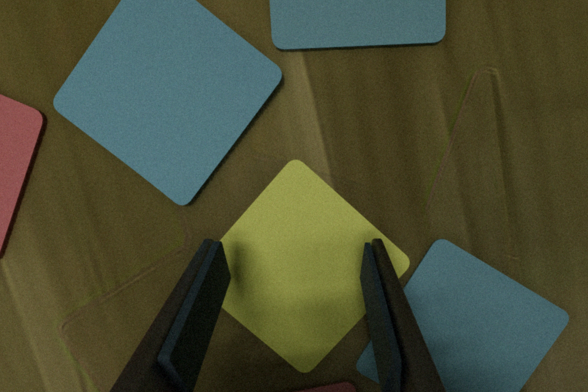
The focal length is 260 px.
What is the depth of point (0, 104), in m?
0.115
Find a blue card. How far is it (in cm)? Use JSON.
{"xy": [186, 80], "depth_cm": 11.5}
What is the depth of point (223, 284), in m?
0.100
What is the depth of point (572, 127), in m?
0.119
